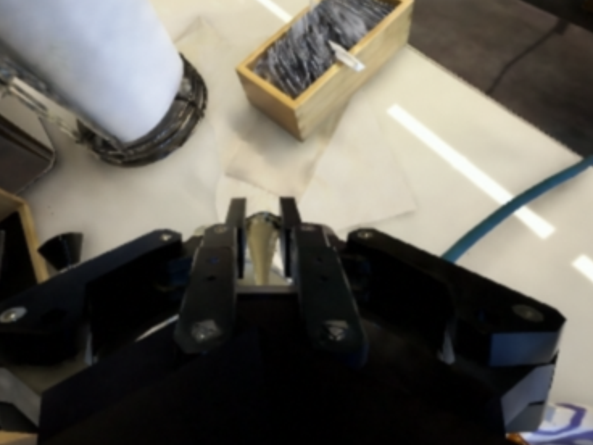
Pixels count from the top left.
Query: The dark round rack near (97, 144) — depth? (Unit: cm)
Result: Close to 37.0 cm.
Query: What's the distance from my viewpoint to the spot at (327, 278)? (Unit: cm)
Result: I'd say 9.2 cm.
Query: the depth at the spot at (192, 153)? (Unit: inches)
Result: 15.2 in from the camera.
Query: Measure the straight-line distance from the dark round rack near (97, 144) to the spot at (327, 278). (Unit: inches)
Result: My estimate is 14.9 in.
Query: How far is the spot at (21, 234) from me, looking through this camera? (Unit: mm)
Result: It's about 370 mm away.
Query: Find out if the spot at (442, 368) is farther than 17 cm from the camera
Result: Nope
